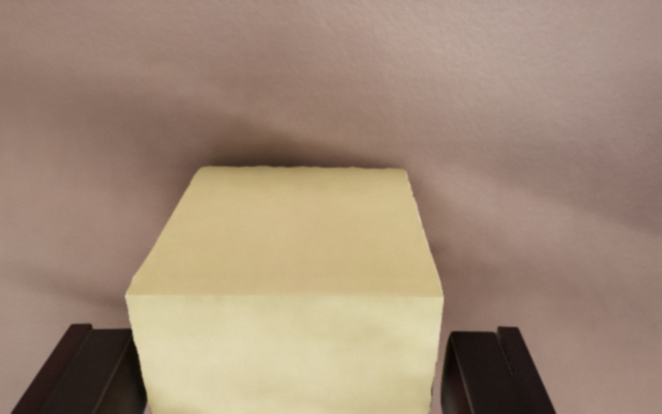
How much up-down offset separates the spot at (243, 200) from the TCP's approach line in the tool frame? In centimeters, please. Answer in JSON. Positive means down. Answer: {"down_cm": -2.9}
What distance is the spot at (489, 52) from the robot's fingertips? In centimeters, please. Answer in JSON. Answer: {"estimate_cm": 8.5}
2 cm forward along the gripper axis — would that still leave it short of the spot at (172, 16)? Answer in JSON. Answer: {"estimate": true}
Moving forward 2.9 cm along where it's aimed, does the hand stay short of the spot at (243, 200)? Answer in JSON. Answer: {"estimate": false}
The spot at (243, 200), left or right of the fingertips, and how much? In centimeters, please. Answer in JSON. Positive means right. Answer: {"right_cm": -1.3}
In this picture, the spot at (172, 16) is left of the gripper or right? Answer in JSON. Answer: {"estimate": "left"}
